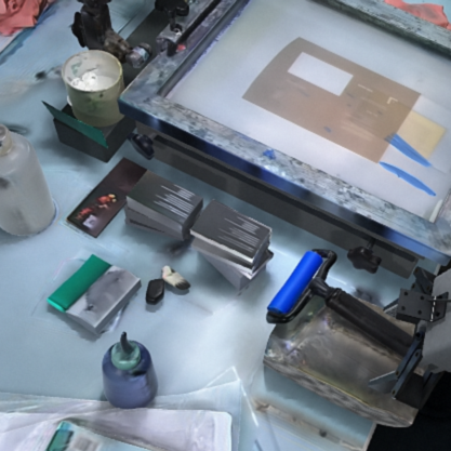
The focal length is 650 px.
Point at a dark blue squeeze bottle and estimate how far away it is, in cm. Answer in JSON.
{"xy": [137, 379], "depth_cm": 72.9}
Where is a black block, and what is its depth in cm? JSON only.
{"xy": [155, 284], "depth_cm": 86.7}
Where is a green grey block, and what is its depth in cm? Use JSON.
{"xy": [92, 282], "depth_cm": 86.4}
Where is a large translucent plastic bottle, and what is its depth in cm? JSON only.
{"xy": [20, 195], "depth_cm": 82.3}
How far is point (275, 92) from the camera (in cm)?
96.0
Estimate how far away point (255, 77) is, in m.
0.970
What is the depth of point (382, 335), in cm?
80.3
